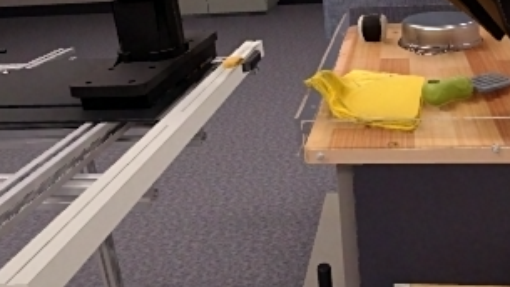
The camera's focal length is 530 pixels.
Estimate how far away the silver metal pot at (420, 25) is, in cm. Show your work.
True size ≈ 8.7 cm
Edge pixels: (401, 33), (479, 33)
Size in the image = 479 - 401 = 78 px
Depth = focal length × true size / size in the image = 530 × 8.7 / 78 = 59.1 cm
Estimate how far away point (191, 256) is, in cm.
124.4
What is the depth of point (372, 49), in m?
0.613
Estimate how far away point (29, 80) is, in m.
0.554
